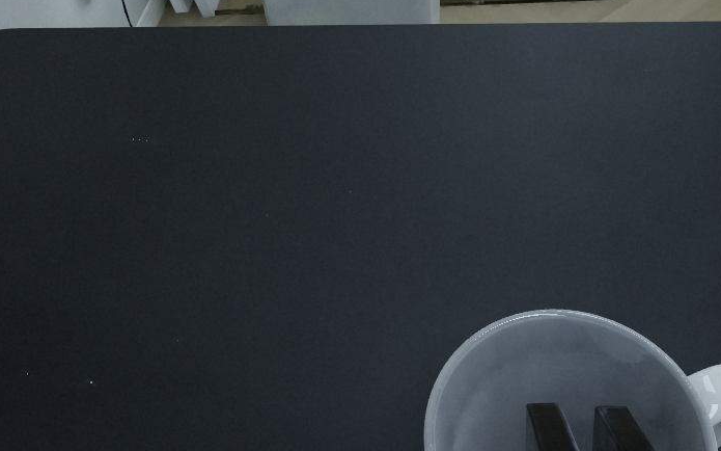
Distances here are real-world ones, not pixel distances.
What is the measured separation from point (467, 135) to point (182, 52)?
0.220 meters

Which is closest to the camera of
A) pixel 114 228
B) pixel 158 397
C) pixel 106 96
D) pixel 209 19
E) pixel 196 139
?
pixel 158 397

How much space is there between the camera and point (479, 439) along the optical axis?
0.294 meters

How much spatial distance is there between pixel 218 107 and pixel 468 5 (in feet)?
4.469

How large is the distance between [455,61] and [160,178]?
21.1 cm

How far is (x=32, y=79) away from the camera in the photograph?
53.8 centimetres

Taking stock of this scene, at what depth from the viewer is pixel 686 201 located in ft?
1.377

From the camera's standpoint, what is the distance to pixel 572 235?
0.413 metres

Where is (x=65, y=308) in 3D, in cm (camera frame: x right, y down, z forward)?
(-15.9, 4.4, 41.7)

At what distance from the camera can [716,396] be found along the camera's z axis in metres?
0.241

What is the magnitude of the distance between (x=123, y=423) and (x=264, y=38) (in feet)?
0.951

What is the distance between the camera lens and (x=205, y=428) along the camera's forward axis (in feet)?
1.204

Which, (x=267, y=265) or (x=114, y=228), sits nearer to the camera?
(x=267, y=265)

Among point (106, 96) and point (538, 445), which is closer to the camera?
point (538, 445)

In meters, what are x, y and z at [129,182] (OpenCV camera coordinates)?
(-0.142, -0.027, 0.469)

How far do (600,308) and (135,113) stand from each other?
32.3cm

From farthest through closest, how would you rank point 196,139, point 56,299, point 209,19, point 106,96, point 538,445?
point 209,19
point 106,96
point 196,139
point 56,299
point 538,445

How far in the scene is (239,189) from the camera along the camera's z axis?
45.7 cm

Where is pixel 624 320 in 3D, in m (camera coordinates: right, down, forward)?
(0.136, 0.049, 0.378)

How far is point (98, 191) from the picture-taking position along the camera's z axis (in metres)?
0.467

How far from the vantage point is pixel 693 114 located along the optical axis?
460 mm

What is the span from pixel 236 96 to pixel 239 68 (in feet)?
0.094

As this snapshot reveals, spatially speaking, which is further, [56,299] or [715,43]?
[715,43]
